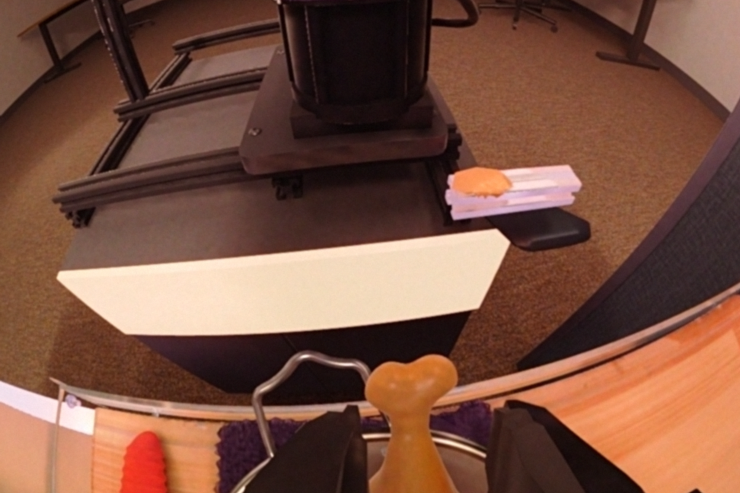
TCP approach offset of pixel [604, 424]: 3.6 cm
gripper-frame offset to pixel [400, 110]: left 0.3 cm, up 10.8 cm and forward 13.0 cm
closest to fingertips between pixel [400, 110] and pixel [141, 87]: pixel [400, 110]
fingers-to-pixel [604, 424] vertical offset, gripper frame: down 3.7 cm
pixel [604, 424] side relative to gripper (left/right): right
